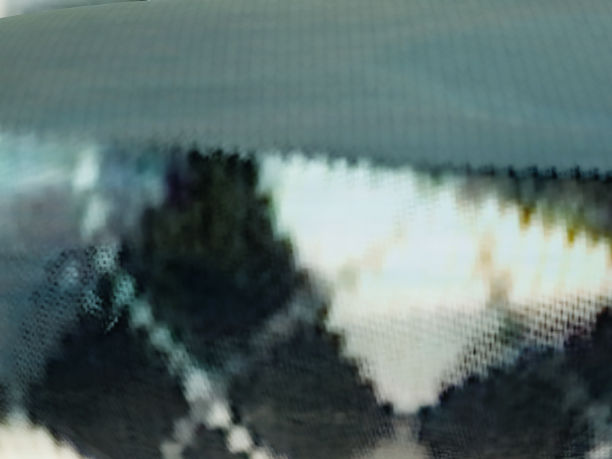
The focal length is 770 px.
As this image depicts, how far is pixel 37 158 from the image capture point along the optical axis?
7.0 cm

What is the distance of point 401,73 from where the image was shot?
0.07m

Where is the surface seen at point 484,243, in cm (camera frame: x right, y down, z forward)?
(1.5, 0.1, 6.4)

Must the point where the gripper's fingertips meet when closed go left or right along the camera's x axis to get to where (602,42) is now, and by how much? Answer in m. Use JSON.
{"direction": "right", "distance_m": 0.030}

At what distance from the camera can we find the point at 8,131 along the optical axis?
0.07m

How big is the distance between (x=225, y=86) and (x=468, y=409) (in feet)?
0.12

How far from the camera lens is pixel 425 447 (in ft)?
0.23

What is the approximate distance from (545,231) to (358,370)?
20 millimetres

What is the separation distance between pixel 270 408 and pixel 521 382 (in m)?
0.02

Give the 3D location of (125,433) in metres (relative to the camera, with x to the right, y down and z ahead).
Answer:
(-0.017, 0.019, 0.072)

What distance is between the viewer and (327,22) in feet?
0.25

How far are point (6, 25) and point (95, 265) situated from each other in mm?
34

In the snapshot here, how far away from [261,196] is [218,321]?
11 mm

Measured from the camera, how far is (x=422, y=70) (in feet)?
0.23

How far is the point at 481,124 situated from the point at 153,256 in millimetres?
31

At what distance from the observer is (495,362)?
65mm

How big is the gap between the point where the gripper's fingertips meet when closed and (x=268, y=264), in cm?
2.7

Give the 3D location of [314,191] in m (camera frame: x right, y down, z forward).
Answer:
(0.001, -0.003, 0.066)

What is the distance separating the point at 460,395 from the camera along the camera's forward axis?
67mm

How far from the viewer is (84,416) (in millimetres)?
71

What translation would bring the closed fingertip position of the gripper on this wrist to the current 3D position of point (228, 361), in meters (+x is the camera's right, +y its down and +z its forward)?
(-0.005, 0.001, -0.025)
